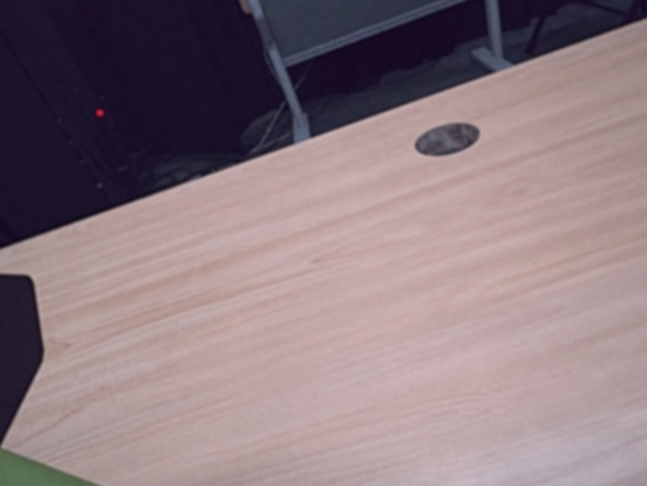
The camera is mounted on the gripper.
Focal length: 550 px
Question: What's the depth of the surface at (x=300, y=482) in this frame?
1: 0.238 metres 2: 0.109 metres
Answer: 1

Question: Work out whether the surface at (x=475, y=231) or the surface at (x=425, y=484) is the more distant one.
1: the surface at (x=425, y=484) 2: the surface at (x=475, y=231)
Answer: 2

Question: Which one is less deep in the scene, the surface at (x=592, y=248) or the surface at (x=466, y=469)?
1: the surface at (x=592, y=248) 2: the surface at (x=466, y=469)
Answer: 2

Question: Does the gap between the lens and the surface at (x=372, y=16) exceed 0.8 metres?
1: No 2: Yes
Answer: 2

